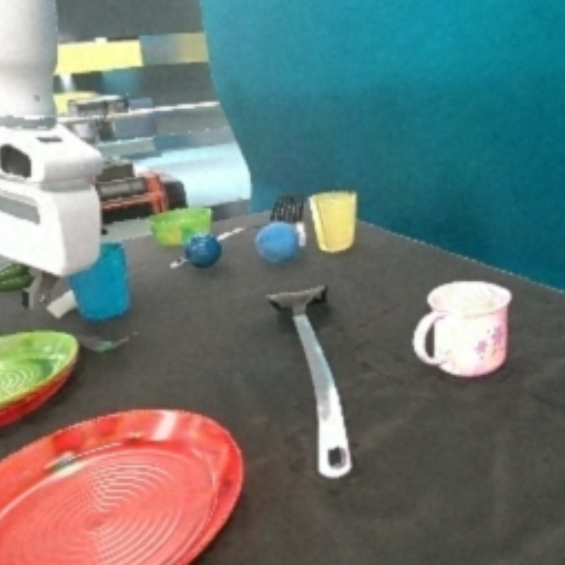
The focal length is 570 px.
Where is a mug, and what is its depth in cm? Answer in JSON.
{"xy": [481, 340], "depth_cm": 49.1}
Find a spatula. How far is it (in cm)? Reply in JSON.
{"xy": [293, 302], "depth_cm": 60.6}
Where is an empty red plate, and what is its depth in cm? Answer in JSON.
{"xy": [60, 543], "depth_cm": 35.3}
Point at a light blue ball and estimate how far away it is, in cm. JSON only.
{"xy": [282, 244], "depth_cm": 87.1}
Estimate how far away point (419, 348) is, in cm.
48.6
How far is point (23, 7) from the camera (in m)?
0.43
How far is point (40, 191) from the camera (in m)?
0.45
